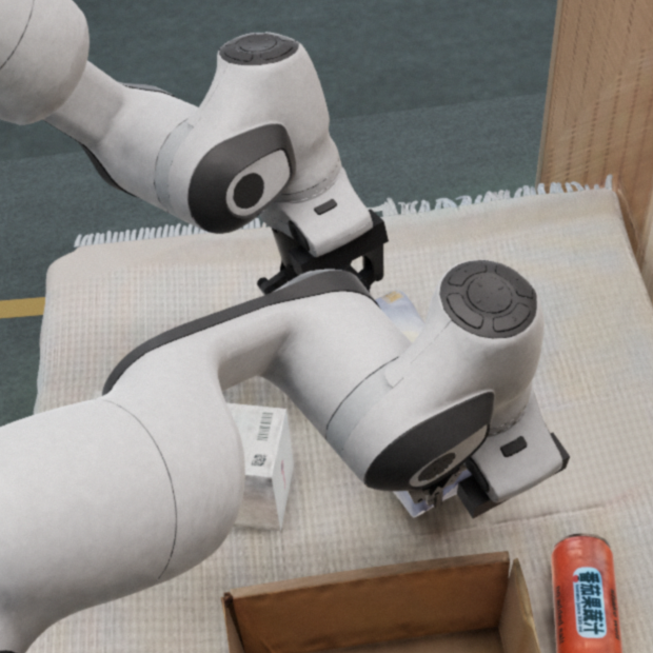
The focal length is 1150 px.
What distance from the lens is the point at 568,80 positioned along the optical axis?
1.718 metres

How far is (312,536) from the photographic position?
1.167 m

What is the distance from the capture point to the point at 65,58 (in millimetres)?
805

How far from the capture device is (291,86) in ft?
3.233

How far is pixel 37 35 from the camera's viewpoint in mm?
780

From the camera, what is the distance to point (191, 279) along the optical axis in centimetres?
141.9

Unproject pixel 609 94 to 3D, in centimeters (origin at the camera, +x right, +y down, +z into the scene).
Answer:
(37.1, -30.5, 151.0)

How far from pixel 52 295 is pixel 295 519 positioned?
45.3 centimetres

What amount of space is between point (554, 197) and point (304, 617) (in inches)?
27.38

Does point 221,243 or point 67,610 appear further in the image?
point 221,243

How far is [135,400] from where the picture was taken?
636 mm

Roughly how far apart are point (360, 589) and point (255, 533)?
0.631 feet

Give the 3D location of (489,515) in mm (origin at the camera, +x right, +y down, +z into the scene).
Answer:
(167, 194, 1172)

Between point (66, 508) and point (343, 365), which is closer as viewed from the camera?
point (66, 508)

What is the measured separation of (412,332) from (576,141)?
2.218 ft

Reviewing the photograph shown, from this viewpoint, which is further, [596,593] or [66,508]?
[596,593]

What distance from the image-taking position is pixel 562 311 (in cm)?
135.1
